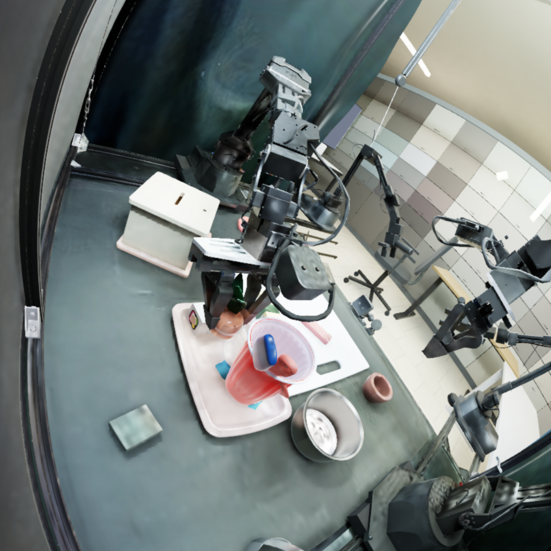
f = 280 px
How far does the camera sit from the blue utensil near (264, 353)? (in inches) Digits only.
9.8
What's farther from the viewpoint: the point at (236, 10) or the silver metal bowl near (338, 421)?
point at (236, 10)
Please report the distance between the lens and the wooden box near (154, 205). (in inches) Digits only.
16.2
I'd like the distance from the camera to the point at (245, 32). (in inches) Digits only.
23.0
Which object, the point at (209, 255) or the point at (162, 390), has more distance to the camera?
point at (162, 390)
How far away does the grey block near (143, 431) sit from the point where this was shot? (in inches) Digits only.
9.8
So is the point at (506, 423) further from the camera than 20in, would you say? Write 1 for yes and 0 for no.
1
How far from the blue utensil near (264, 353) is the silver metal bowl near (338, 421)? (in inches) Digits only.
10.5
